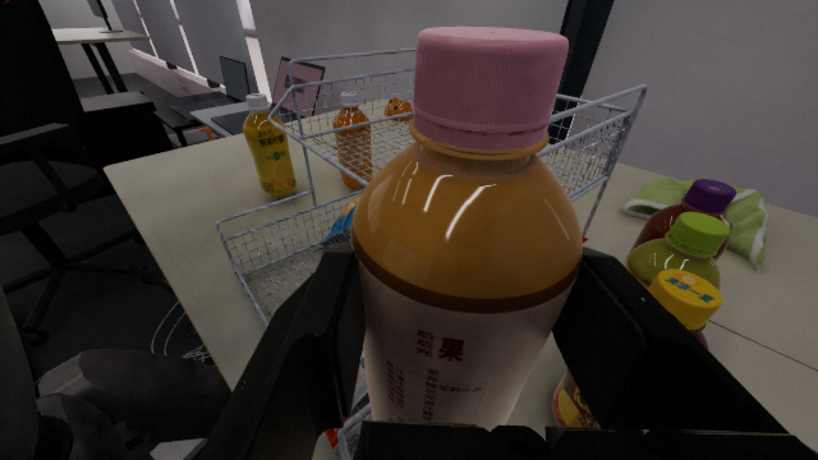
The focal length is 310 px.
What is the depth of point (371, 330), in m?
0.086
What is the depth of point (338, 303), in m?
0.061
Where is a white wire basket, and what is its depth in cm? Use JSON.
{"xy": [226, 248], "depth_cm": 36.0}
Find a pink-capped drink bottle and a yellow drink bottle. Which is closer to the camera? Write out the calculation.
Pink-capped drink bottle: at (439, 307), depth ≈ 6.4 cm
Yellow drink bottle: at (281, 179), depth ≈ 53.3 cm
Depths: 6.4 < 53.3
Answer: pink-capped drink bottle
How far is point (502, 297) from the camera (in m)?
0.062
